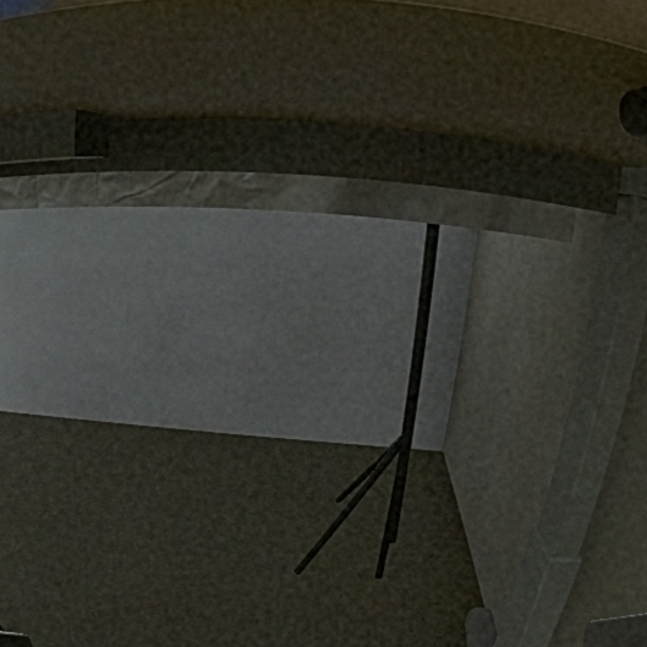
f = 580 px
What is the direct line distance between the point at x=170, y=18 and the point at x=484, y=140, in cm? 39.7cm
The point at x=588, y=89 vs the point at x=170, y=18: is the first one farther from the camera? Yes
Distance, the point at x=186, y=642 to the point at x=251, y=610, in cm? 15.1cm
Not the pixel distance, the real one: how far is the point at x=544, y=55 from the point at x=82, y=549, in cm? 128.2cm
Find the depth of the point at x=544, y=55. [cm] 16.8cm
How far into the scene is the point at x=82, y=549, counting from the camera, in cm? 113.3cm
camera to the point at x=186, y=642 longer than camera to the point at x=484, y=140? Yes
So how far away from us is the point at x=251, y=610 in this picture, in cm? 100.9cm
